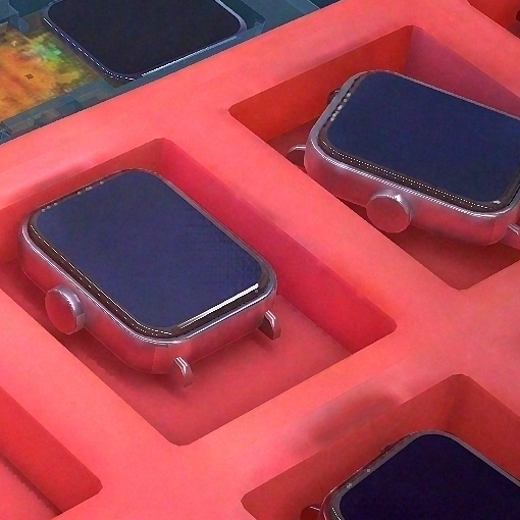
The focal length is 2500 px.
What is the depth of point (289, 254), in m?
0.474
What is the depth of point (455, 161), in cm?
49.6
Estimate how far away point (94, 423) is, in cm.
42.8
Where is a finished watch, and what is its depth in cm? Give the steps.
Location: (151, 317)
Edge pixels: (49, 202), (225, 346)
Apparent span = √((225 - 49)² + (346 - 202)²) = 227 px
True span ≈ 4.4 cm
Distance = focal length · true span / apparent span = 2500 · 4.4 / 227 = 48.5 cm
